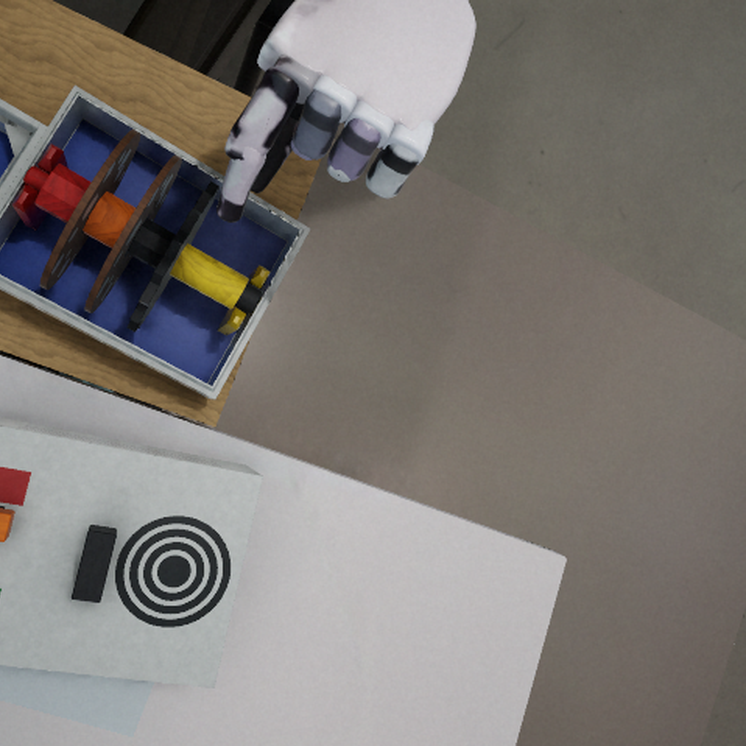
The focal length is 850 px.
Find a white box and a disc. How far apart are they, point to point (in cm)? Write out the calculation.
White box: at (45, 559), depth: about 49.5 cm
Disc: at (77, 234), depth: about 50.3 cm
Gap across the image: about 19.2 cm
Depth gap = 50.3 - 49.5 = 0.8 cm
Straight-line distance = sqrt(gap across the image^2 + depth gap^2) = sqrt(19.2^2 + 0.8^2) = 19.2 cm
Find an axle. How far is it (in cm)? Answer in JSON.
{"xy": [204, 274], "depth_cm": 53.2}
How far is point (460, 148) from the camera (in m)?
1.492
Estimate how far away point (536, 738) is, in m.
1.523
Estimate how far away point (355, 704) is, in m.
0.640
